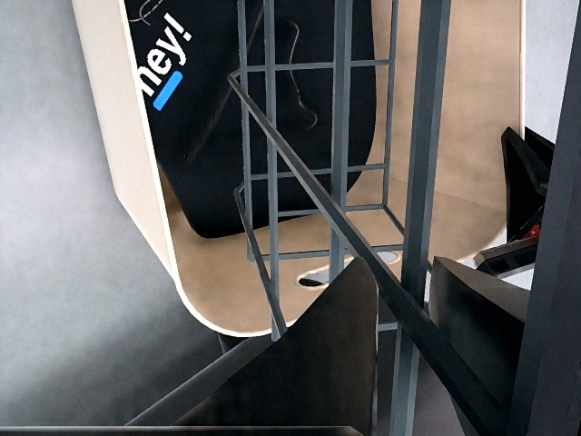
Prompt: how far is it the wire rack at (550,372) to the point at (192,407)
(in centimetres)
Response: 44.2

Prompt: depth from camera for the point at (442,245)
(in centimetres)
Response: 42.0

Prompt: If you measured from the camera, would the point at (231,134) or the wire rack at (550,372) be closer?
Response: wire rack at (550,372)

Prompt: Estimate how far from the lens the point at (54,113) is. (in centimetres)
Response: 46.7

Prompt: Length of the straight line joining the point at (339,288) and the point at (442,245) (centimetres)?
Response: 35.9

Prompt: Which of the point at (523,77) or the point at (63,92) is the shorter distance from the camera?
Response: point at (523,77)

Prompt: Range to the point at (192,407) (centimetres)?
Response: 45.5

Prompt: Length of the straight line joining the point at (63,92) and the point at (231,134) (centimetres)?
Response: 14.3

